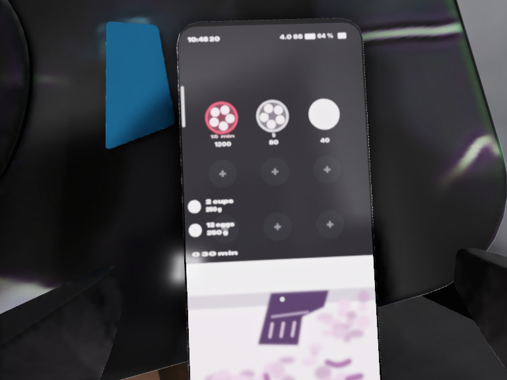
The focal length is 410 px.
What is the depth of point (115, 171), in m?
0.163
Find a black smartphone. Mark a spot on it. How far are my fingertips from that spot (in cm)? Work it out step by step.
Where the fingertips would meet: at (289, 277), depth ≈ 10.7 cm
Black smartphone: at (255, 176), depth ≈ 15.6 cm
Forward = object depth − fingertip depth = 15.6 − 10.7 = 4.9 cm
Right of the fingertips ≈ -0.9 cm
Down from the fingertips ≈ -2.8 cm
Distance = √(forward² + right² + down²) = √(4.9² + (-0.9)² + (-2.8)²) = 5.7 cm
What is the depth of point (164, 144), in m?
0.164
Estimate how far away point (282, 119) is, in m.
0.157
